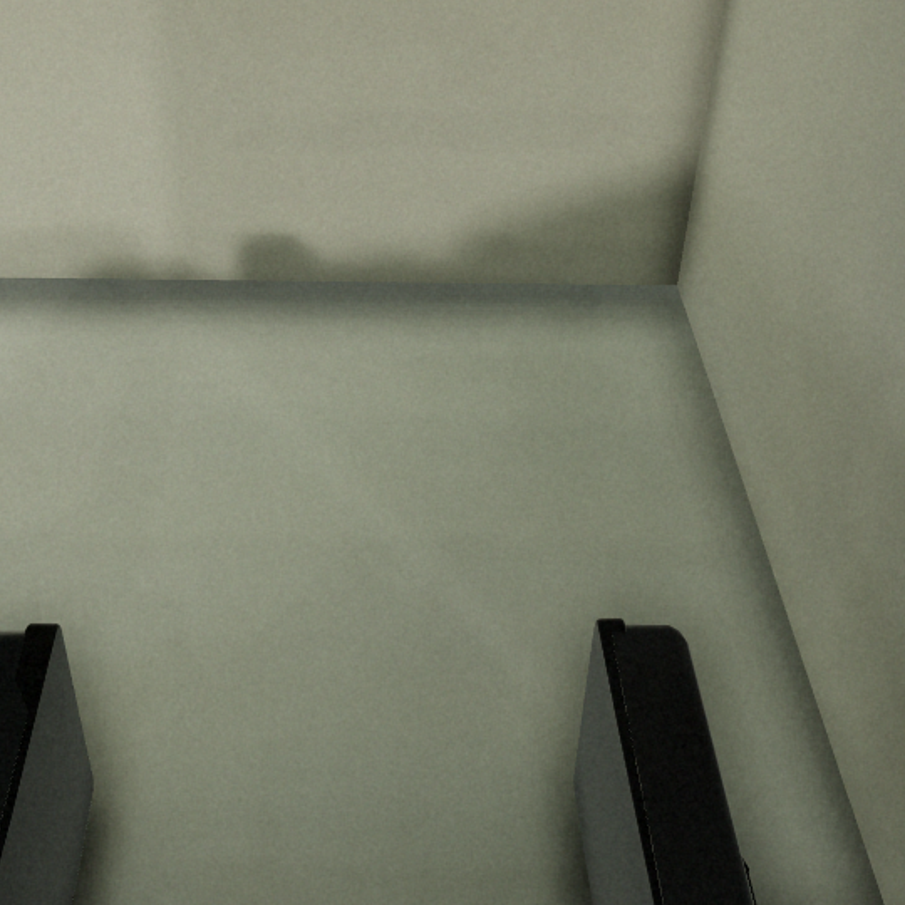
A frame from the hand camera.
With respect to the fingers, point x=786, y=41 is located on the right.
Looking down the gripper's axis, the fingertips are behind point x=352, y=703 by 0.8 cm.
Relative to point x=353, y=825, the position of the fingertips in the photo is higher.
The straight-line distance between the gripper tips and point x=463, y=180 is 7.9 cm.
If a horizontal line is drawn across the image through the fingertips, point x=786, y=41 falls above it.
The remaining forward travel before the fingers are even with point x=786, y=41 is 5.1 cm.
